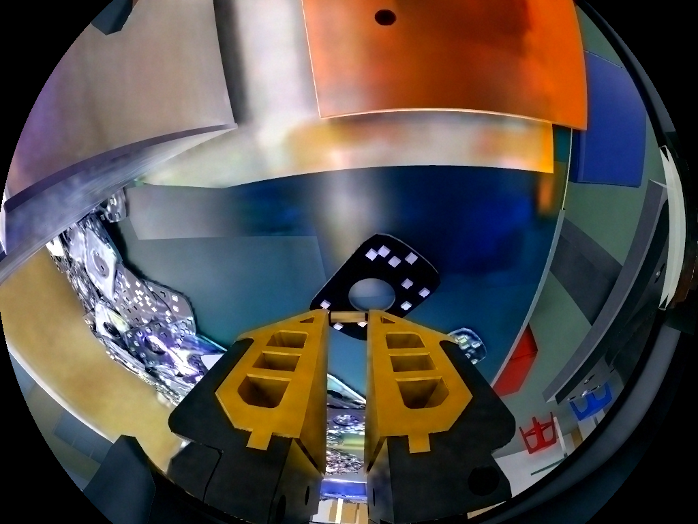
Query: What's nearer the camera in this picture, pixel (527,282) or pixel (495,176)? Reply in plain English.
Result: The closer one is pixel (495,176).
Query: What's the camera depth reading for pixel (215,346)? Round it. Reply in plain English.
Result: I'd say 15 cm.
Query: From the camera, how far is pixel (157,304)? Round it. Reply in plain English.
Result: 13 cm or so.
